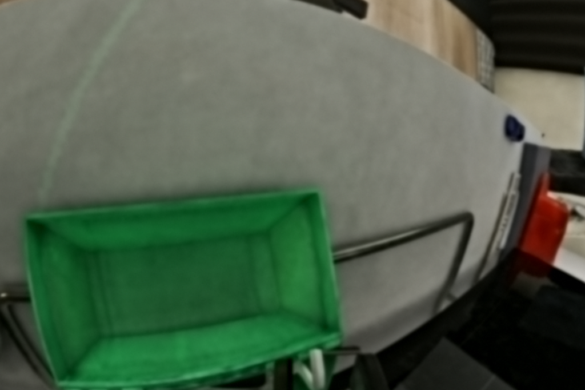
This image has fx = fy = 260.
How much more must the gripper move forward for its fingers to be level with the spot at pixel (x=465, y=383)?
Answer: 36 millimetres.
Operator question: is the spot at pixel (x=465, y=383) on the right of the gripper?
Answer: Yes.
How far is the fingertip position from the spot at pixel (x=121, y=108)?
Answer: 138 millimetres.
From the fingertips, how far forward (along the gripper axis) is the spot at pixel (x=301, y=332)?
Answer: 37 millimetres.
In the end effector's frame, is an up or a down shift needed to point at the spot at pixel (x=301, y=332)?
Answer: Down.
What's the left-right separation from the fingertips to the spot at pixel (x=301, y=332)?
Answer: Left: 5 millimetres.
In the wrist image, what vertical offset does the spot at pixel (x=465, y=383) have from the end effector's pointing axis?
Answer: Down: 108 millimetres.
